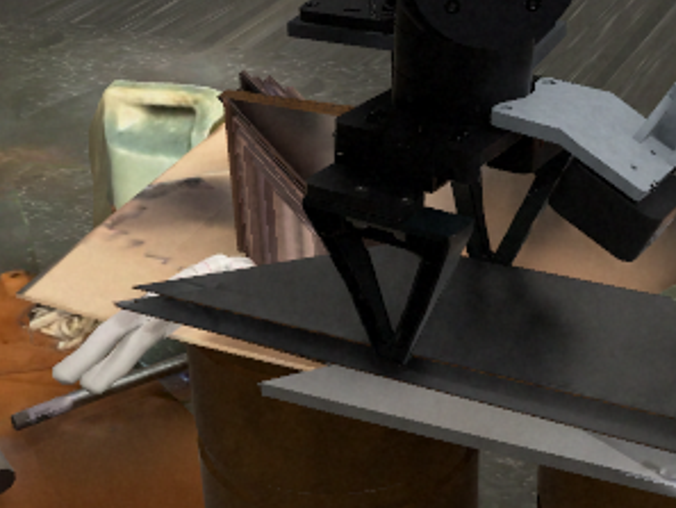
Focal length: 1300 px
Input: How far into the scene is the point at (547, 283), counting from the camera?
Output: Close to 0.596 metres.
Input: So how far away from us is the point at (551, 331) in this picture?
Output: About 0.559 metres from the camera.
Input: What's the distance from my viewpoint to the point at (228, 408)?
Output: It's 0.723 metres away.
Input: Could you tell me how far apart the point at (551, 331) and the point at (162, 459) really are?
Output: My estimate is 0.873 metres.
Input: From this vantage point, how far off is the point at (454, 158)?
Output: About 0.493 metres from the camera.
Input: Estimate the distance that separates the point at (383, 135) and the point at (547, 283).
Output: Best guess: 0.133 metres.
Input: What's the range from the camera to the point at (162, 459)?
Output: Somewhere near 1.367 metres.
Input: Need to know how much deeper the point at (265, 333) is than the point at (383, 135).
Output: Roughly 0.077 metres.
